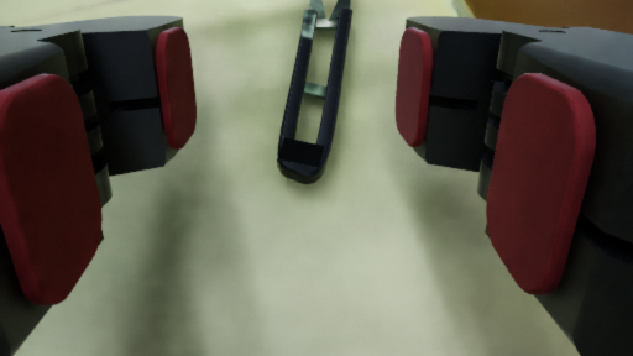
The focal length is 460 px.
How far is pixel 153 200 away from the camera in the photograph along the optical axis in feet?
0.586

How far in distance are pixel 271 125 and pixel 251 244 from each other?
0.178 feet

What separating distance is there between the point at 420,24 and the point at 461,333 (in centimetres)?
10.3

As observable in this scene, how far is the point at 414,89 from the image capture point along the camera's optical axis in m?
0.134

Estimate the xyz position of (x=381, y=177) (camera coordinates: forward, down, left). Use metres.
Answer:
(0.185, 0.000, -0.026)

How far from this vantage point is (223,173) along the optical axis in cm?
18.5

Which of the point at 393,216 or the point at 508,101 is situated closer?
the point at 508,101

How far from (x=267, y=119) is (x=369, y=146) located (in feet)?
0.149

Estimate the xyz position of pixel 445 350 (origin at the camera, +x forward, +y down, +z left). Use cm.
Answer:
(15.4, 5.8, -4.4)

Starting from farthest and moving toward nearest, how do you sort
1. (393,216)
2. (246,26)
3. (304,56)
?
1. (246,26)
2. (304,56)
3. (393,216)

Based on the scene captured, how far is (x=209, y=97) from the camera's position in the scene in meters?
0.203

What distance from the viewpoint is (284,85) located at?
0.680ft

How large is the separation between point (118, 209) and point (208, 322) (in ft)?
0.190

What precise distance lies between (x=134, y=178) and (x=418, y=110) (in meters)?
0.117

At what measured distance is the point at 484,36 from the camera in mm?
116

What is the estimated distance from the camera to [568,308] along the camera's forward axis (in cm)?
6.7

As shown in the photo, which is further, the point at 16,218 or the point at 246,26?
the point at 246,26

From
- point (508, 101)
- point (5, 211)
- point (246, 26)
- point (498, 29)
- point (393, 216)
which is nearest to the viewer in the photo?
point (5, 211)

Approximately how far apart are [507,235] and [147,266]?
129 millimetres

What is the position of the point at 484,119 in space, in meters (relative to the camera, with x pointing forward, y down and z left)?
(0.123, -0.016, -0.045)

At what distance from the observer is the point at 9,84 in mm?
64

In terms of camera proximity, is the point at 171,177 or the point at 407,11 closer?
the point at 171,177

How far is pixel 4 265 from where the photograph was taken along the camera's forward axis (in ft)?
0.204
